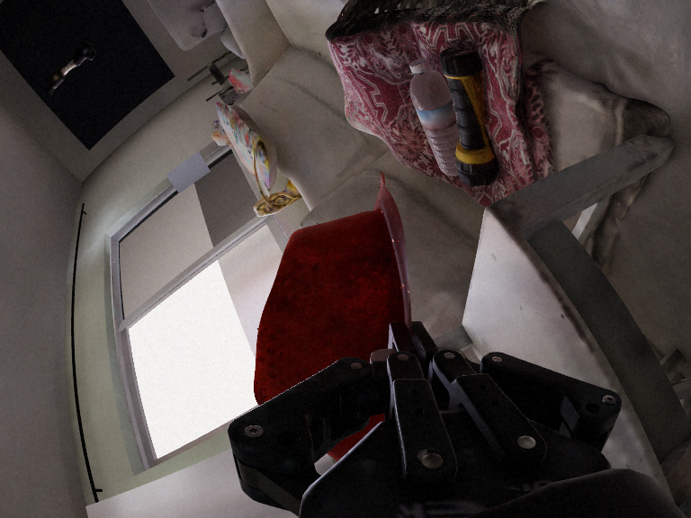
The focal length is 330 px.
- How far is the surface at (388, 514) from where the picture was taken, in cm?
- Somewhere near 5.2 centimetres.
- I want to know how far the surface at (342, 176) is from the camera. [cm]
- Depth: 88.3 centimetres.
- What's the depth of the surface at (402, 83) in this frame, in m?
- It's 0.457 metres away.
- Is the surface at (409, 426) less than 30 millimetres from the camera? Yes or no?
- No
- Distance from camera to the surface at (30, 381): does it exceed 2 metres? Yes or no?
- No
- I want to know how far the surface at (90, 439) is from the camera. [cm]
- 102.7 centimetres from the camera.
